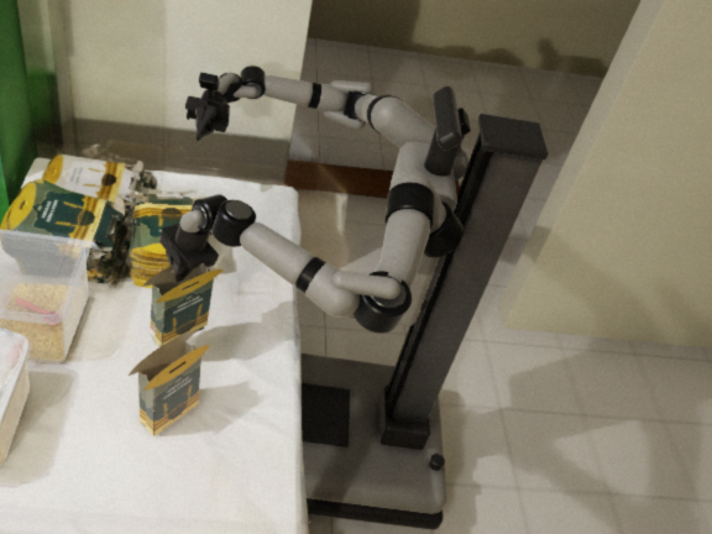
**How much distance separates the camera from the clear plastic container near (17, 277)? [metres]**
It's roughly 1.43 meters from the lens.

**Compute the norm of the vector from the clear plastic container near (17, 277) to pixel (110, 177). [metres]**
Best guess: 0.48 meters.

**As seen in the photo, which lies farther from the camera: pixel (110, 177) or pixel (401, 187)?**
I think pixel (110, 177).

**how far apart pixel (244, 73) and pixel (495, 188)
[metres]**
It comes to 0.71 meters.

**Tell me: pixel (495, 188) or pixel (244, 73), which is nearer the camera?**
It's pixel (495, 188).

**Please tell me the depth of pixel (378, 387) as seen from the camera. [metres]**
Roughly 2.29 meters.

**How much distance separates the camera from pixel (218, 223)? [metres]**
About 1.25 meters from the camera.

